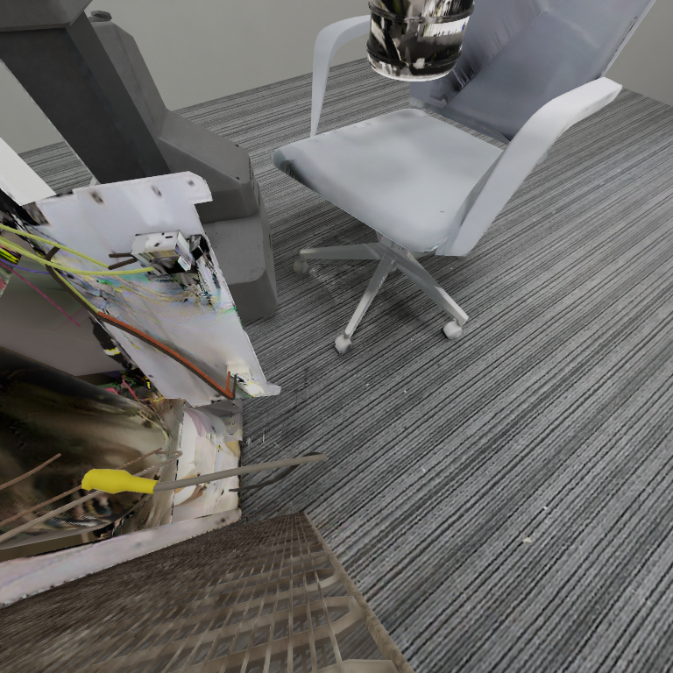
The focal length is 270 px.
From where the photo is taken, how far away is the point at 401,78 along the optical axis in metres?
0.423

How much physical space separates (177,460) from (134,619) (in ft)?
1.268

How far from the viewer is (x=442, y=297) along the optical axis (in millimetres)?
887

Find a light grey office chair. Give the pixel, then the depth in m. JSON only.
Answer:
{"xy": [513, 99], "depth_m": 0.626}

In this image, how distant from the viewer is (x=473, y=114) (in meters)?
0.720

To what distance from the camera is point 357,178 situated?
601mm

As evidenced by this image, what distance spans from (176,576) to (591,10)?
99.4cm

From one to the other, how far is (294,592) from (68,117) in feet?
2.600

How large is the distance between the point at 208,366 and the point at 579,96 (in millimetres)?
703

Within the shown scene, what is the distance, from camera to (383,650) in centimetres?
7.5

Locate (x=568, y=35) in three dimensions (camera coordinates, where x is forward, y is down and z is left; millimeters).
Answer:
(511, -571, -440)

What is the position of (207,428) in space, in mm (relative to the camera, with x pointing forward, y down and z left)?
(672, 228, 322)

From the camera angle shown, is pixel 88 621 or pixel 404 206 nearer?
pixel 88 621

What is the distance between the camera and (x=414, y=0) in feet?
1.156

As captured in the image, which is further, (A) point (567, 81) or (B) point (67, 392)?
(A) point (567, 81)

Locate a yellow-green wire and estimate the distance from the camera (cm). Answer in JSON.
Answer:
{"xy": [103, 273], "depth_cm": 22.8}

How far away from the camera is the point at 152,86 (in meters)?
0.712

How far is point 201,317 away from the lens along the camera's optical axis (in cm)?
32.0

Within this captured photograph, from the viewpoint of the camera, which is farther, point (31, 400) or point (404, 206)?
point (404, 206)
